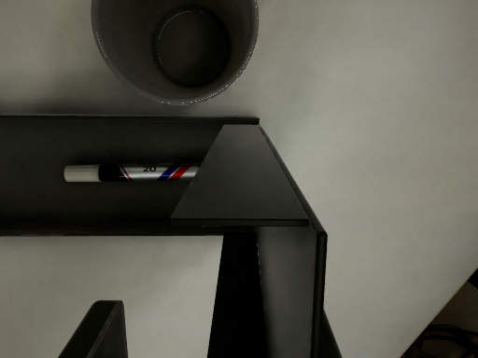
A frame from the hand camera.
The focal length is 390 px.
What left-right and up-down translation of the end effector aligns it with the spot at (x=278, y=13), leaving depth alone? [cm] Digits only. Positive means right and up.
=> 4.0, 11.7
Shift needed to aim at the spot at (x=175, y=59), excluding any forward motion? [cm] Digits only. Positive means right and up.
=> -4.4, 8.0
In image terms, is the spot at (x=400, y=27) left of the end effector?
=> no
